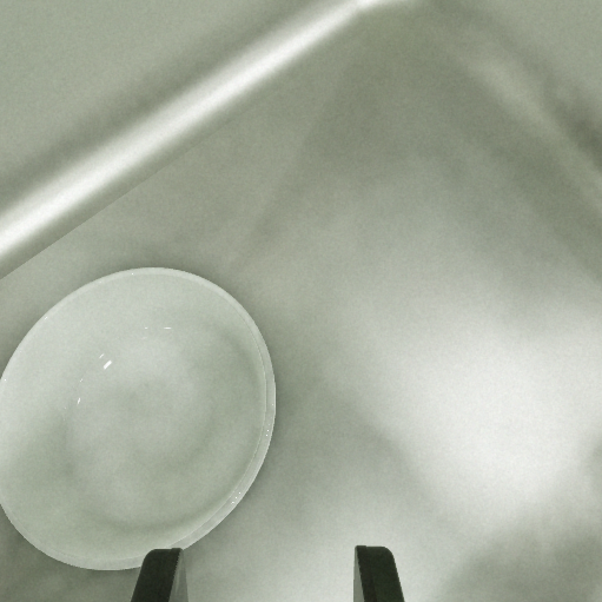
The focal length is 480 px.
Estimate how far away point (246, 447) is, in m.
0.212
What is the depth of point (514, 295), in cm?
23.6
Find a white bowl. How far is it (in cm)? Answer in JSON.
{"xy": [157, 351], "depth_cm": 23.9}
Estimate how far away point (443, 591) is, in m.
0.206
